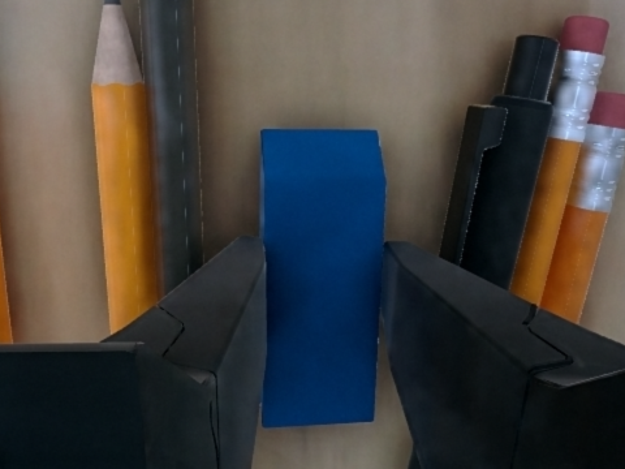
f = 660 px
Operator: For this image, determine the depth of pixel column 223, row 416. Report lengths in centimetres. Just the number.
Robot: 6.5
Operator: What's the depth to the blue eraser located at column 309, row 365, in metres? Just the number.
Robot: 0.109
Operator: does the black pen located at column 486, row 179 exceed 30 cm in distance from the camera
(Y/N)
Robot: N
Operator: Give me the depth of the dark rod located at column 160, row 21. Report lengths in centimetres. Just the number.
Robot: 9.5
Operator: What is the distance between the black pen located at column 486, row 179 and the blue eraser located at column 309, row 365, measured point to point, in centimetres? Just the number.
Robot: 4.2
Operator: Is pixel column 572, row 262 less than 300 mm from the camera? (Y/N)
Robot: Y
